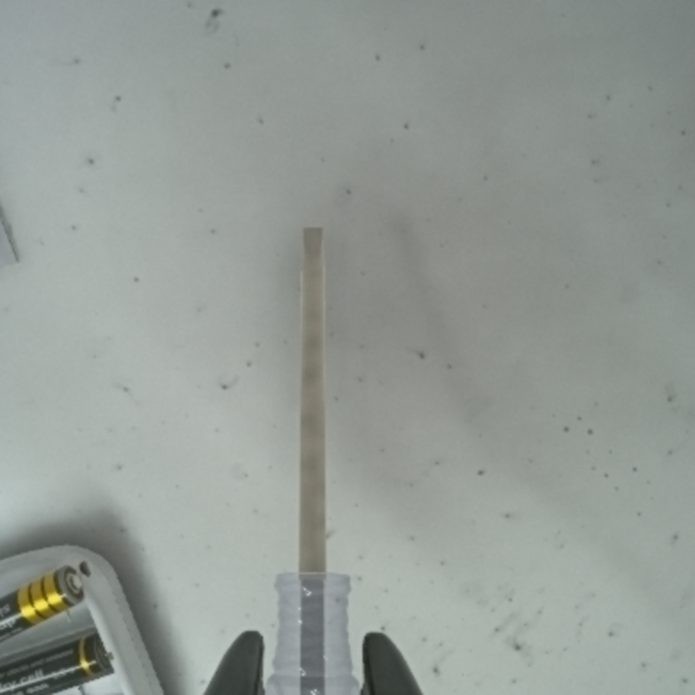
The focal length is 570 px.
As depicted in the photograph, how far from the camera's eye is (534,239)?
6.62 inches

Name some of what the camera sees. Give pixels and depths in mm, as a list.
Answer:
- black battery (52,672): 132 mm

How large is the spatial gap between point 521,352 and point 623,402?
0.034m

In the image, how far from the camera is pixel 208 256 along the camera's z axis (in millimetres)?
155

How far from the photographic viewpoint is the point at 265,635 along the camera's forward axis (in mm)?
158

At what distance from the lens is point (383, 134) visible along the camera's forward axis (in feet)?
0.529

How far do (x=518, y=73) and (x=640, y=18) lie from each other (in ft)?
0.118

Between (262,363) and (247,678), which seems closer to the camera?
(247,678)

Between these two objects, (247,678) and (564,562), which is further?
(564,562)

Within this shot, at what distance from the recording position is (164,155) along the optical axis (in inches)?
6.01

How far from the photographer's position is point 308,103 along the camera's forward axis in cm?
15.8

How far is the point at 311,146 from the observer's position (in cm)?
15.8

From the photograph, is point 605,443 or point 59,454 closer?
point 59,454

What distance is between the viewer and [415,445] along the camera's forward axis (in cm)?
16.4

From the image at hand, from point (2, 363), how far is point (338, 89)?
0.378 ft

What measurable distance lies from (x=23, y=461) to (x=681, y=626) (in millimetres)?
200

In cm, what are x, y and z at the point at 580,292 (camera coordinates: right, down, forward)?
(6.4, -1.5, 17.0)

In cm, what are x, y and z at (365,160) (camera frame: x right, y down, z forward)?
(0.4, -4.9, 16.1)
